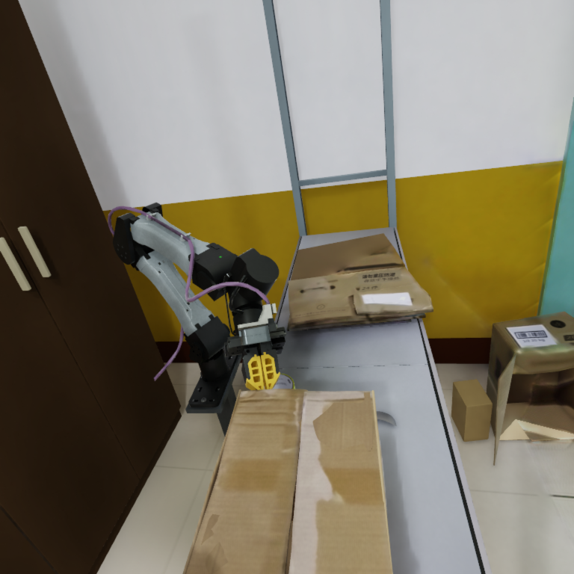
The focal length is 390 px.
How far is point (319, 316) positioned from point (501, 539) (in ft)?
3.22

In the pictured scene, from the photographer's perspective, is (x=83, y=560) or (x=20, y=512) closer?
(x=20, y=512)

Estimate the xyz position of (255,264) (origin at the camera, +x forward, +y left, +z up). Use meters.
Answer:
(0.634, 0.050, 0.036)

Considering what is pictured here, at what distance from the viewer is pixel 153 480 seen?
1.66 m

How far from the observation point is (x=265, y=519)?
418 millimetres

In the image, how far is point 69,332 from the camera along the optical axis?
4.161ft

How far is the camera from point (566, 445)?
58.85 inches

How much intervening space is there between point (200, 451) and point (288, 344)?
3.322 ft

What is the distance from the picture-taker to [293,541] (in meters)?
0.40

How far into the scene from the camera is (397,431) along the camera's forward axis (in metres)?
0.73

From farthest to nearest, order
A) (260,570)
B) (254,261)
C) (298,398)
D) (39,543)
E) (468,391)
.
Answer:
1. (468,391)
2. (39,543)
3. (254,261)
4. (298,398)
5. (260,570)

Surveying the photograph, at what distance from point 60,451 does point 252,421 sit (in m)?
0.99

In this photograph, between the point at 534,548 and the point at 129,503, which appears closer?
the point at 534,548

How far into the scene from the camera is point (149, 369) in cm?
167.6

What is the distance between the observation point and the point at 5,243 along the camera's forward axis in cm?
104.0

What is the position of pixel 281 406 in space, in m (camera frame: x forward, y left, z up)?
(0.557, 0.008, -0.171)

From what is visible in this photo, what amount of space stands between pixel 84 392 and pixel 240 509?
1.09 m

